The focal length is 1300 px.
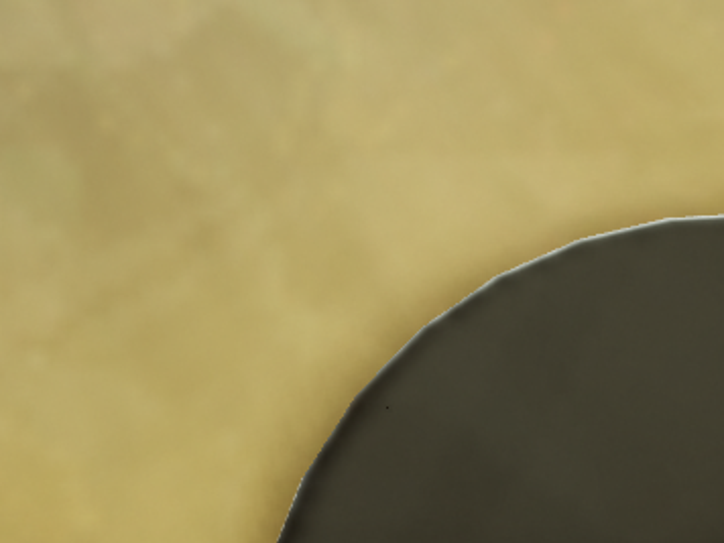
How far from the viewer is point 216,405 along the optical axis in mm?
318

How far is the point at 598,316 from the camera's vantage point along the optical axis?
0.983 feet

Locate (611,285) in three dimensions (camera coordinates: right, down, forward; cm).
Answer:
(5.8, 0.3, 30.3)

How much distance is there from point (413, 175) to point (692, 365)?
93mm

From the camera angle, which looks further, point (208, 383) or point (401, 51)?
point (401, 51)

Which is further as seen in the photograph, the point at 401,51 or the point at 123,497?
the point at 401,51

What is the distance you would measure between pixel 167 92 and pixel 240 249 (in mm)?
56

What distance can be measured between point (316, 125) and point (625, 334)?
0.355 ft

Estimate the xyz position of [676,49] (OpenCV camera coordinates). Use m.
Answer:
(0.087, -0.062, 0.363)

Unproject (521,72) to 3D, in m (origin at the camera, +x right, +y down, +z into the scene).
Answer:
(0.044, -0.055, 0.362)

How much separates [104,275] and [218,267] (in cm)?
3.0

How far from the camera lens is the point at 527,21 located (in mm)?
370

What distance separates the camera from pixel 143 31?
1.231 ft

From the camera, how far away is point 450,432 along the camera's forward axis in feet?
0.944

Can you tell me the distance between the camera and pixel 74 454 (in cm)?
31.3

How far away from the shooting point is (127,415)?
0.318 metres

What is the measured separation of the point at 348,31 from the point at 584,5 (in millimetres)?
68

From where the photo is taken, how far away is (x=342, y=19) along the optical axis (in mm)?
374

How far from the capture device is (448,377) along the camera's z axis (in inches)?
11.58

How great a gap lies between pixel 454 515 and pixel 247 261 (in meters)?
0.094
